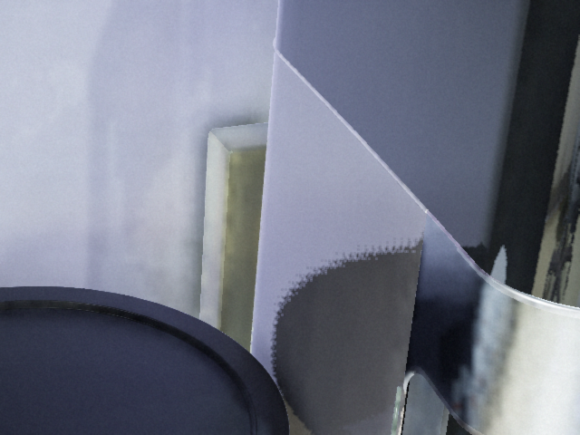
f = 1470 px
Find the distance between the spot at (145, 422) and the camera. 47.5 cm
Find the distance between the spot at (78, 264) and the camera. 59.7 cm
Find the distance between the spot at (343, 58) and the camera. 42.4 cm
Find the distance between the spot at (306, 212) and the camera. 46.4 cm
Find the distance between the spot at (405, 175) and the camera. 39.1 cm
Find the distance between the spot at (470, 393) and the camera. 36.6 cm
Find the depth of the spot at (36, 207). 57.8 cm
